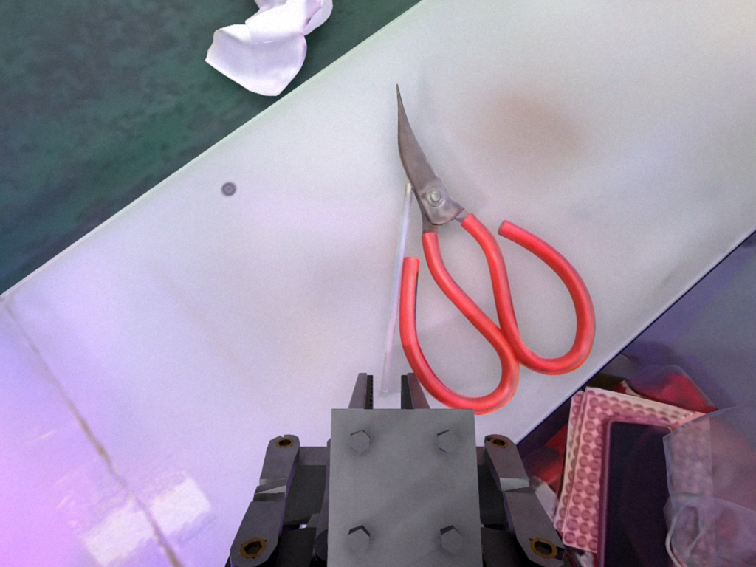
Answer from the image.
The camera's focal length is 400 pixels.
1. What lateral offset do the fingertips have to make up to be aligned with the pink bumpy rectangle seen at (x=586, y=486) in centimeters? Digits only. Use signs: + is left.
-23.7
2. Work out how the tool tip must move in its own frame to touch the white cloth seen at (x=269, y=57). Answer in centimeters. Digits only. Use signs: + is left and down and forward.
(8.5, -20.6, 13.3)
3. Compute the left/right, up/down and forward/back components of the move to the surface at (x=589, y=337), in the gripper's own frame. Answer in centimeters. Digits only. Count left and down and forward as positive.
(-11.0, -2.5, 1.8)
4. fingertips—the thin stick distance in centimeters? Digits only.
7.8
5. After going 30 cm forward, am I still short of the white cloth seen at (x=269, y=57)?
No
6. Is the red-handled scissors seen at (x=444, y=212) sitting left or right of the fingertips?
right
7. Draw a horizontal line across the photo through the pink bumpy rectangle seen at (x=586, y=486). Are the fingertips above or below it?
Above
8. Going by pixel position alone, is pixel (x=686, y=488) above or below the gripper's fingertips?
Below
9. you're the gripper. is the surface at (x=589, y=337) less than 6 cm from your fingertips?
No
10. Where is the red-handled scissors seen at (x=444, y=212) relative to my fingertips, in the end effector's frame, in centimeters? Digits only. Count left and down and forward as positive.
(-3.3, -9.1, 3.8)
